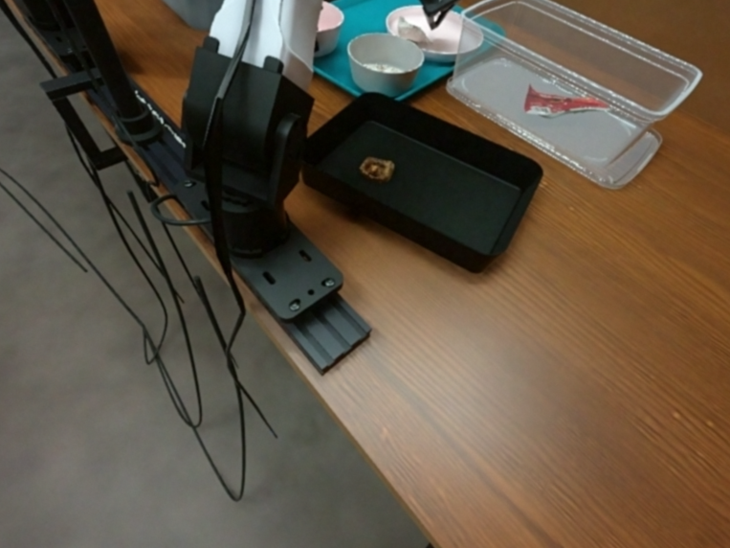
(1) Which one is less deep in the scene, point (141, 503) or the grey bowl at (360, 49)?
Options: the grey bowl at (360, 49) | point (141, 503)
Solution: the grey bowl at (360, 49)
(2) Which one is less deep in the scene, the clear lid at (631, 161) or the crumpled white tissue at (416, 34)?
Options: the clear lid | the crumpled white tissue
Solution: the clear lid
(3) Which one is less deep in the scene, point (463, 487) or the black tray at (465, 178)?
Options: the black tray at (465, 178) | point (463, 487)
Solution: point (463, 487)
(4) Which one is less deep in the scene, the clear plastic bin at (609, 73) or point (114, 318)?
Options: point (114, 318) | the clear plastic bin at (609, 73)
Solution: the clear plastic bin at (609, 73)
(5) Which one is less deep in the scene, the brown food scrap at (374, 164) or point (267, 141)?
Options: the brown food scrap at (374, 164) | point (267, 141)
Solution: point (267, 141)
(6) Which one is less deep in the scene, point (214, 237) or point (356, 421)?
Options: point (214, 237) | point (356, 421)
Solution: point (214, 237)
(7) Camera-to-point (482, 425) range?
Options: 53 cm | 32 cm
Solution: 32 cm
